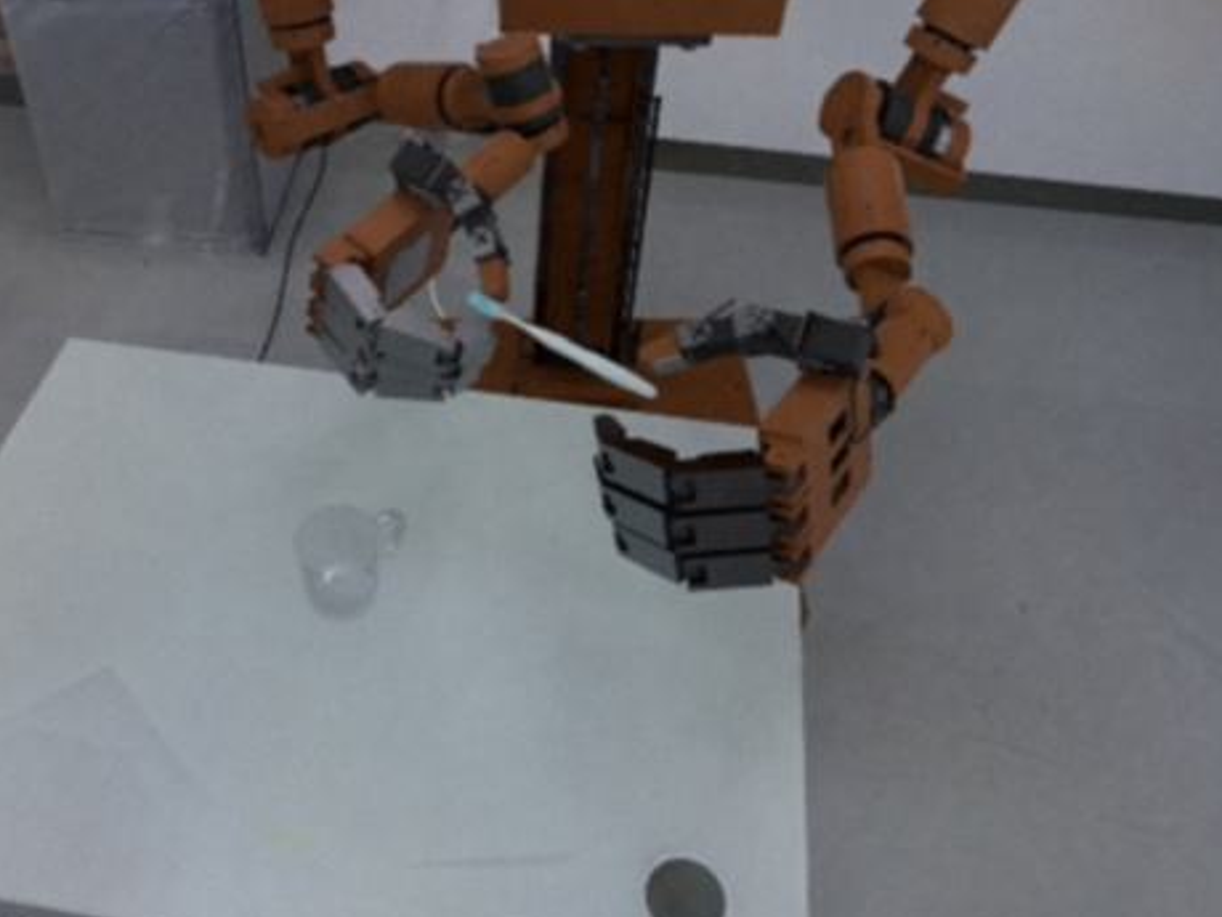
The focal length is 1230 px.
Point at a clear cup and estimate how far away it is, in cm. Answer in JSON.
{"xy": [328, 564], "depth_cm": 114.7}
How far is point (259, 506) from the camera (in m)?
1.214
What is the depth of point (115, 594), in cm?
113.4
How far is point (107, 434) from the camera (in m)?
1.280
